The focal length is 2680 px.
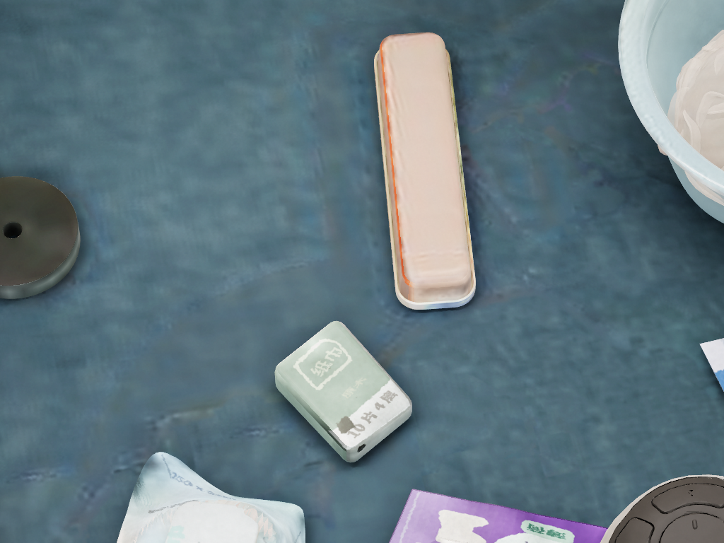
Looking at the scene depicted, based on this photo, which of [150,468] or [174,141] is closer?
[150,468]

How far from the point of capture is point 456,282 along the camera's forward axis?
64.82 inches

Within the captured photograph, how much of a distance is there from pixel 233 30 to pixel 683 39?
297 mm

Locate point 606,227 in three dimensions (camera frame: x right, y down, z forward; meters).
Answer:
(0.155, -0.028, 1.696)

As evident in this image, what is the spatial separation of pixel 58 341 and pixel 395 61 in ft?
0.941

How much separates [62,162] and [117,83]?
0.071 m

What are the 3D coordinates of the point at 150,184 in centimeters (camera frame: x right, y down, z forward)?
(-13.5, -5.5, 171.4)

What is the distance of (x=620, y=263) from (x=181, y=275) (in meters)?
0.275

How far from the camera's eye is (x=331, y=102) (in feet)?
5.737

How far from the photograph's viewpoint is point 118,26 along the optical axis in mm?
1782

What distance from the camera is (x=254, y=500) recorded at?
5.143ft

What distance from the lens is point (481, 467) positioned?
1.605 m

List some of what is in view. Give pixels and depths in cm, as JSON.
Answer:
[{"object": "pink case", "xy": [423, 240], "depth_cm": 166.0}]

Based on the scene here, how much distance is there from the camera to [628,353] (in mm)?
1647

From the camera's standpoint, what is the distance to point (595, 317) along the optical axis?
1.660 meters

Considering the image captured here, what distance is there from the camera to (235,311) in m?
1.664

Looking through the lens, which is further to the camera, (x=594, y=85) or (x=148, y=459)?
(x=594, y=85)
